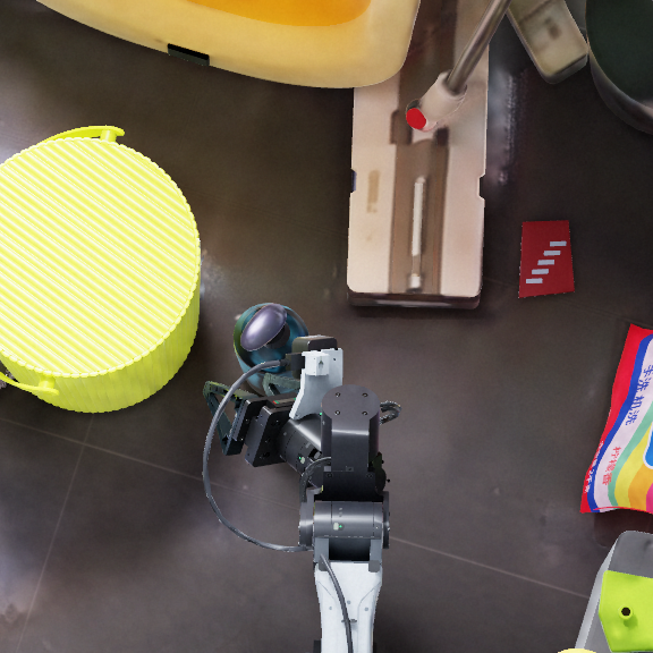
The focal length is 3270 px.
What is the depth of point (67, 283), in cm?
336.1
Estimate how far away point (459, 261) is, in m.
3.578
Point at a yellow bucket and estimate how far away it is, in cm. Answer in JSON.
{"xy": [147, 376], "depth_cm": 347.2}
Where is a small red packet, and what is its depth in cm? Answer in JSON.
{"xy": [542, 269], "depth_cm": 361.1}
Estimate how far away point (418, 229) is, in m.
3.580
